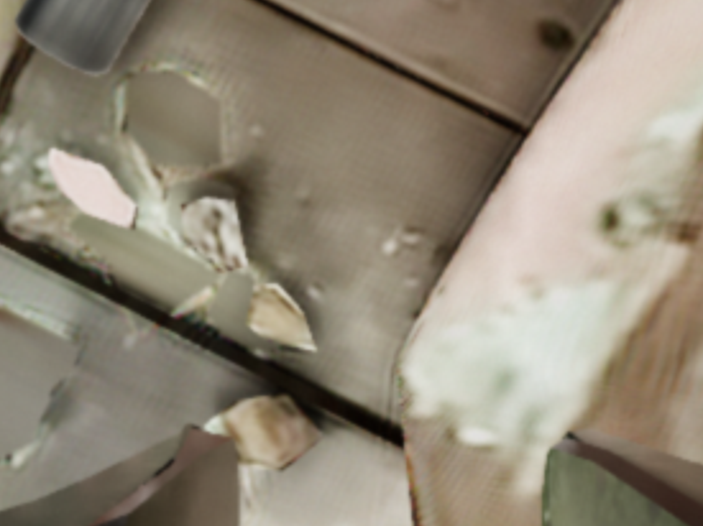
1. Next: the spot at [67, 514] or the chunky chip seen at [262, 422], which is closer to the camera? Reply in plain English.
For the spot at [67, 514] versus the chunky chip seen at [262, 422], closer to the camera is the spot at [67, 514].
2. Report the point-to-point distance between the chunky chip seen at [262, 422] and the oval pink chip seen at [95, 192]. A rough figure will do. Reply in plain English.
The Euclidean distance from the chunky chip seen at [262, 422] to the oval pink chip seen at [95, 192] measures 8 cm.
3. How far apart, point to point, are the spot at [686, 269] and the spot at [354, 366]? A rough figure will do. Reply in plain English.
Between the spot at [686, 269] and the spot at [354, 366], the distance is 15 cm.
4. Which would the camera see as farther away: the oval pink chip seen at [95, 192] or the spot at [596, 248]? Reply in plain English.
From the camera's viewpoint, the farther of the oval pink chip seen at [95, 192] and the spot at [596, 248] is the oval pink chip seen at [95, 192].
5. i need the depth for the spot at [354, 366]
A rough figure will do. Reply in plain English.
Seen from the camera, the spot at [354, 366] lies at a depth of 32 cm.
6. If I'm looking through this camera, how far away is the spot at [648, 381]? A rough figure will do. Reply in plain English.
Judging by eye, the spot at [648, 381] is 18 cm from the camera.
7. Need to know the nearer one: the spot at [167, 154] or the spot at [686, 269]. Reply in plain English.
Measured from the camera, the closer of the spot at [167, 154] and the spot at [686, 269] is the spot at [686, 269].
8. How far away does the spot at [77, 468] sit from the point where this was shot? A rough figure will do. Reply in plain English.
In this image, the depth of the spot at [77, 468] is roughly 33 cm.
